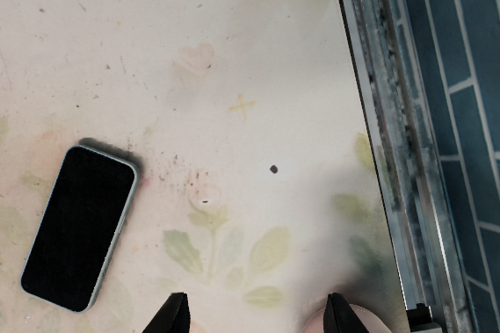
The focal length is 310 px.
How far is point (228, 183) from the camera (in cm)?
30.0
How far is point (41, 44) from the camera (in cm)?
31.2
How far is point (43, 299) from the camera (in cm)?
29.2
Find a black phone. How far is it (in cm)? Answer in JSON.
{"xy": [76, 259], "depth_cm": 29.1}
